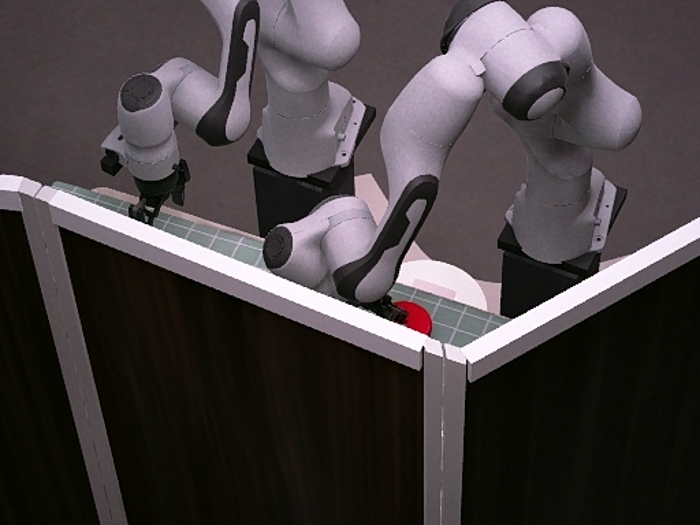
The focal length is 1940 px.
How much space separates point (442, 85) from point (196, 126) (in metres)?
0.504

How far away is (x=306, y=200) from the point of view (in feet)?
11.778

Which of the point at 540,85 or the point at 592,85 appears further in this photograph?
the point at 592,85

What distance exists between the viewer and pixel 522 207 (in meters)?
3.389

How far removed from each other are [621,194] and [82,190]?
38.73 inches

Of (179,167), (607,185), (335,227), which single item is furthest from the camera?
(607,185)

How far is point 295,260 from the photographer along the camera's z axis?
3022mm

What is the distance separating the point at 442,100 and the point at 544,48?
6.86 inches

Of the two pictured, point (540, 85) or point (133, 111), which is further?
point (133, 111)

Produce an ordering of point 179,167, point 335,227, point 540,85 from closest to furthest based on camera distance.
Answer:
point 540,85, point 335,227, point 179,167

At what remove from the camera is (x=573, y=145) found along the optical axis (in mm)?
3260

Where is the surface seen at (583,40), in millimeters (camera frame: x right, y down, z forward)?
(352, -336, 2931)

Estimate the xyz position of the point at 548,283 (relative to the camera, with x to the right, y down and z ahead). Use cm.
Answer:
(35.5, 3.8, 345.5)

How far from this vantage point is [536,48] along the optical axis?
284.5cm

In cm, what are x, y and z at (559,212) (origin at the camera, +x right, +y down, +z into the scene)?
(36.0, -8.6, 332.5)

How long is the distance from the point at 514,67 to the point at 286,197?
34.49 inches

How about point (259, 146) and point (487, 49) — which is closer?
point (487, 49)

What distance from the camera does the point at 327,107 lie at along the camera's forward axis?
136.95 inches

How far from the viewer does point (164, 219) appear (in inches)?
138.53

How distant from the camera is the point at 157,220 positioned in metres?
3.517

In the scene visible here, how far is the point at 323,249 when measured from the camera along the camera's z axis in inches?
119.63

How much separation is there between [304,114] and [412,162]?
1.947ft

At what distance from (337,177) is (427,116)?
0.731m
